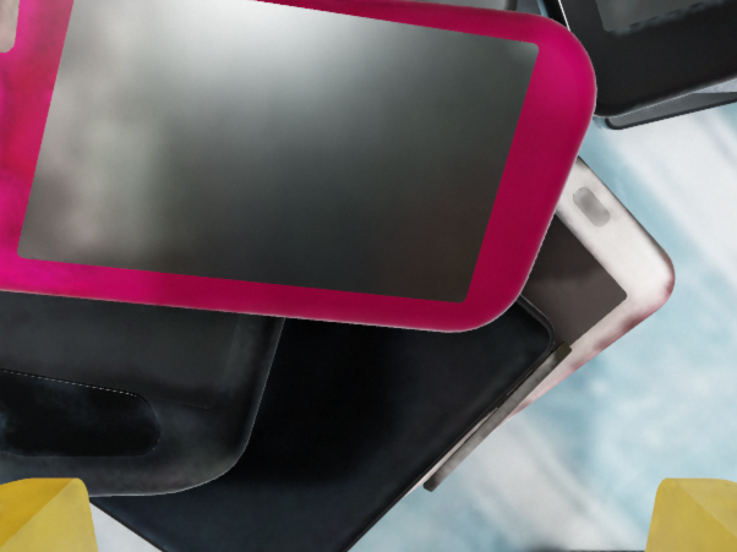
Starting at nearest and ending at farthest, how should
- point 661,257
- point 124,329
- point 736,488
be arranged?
point 736,488 < point 124,329 < point 661,257

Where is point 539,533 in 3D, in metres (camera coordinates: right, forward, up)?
(0.040, 0.218, -0.060)

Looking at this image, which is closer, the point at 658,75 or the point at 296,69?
the point at 296,69

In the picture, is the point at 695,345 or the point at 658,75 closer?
the point at 658,75

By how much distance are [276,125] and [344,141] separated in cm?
1.0

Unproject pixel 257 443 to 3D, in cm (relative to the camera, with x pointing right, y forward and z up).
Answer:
(-2.1, 17.6, -3.2)

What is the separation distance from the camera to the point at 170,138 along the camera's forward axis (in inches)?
5.41

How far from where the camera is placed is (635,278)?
178 millimetres

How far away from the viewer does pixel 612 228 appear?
0.576 ft

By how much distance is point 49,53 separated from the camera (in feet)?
0.436

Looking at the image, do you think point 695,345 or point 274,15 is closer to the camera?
point 274,15

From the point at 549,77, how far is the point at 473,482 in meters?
0.108

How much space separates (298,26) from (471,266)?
0.045 metres

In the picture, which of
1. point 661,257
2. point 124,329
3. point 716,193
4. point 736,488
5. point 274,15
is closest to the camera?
point 736,488

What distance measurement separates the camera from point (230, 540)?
181mm

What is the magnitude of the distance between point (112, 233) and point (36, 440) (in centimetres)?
4.4

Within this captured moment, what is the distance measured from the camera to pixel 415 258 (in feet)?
0.478

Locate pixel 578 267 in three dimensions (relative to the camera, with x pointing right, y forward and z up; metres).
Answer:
(0.040, 0.177, 0.002)

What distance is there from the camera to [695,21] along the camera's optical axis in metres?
0.163

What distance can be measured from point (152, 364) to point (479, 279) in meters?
0.057

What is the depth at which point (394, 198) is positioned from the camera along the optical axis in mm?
143

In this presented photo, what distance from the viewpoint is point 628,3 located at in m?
0.162

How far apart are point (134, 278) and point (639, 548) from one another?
14.1 cm
